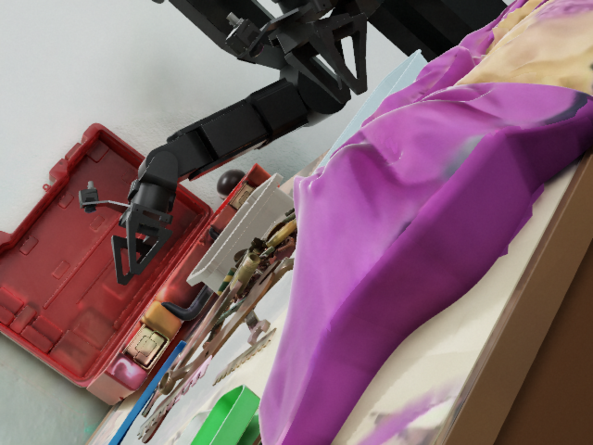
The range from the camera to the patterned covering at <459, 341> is 38.4 centimetres.
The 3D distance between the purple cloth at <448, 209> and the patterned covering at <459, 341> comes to 6.7 centimetres.
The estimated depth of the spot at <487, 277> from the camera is 40.7 centimetres.
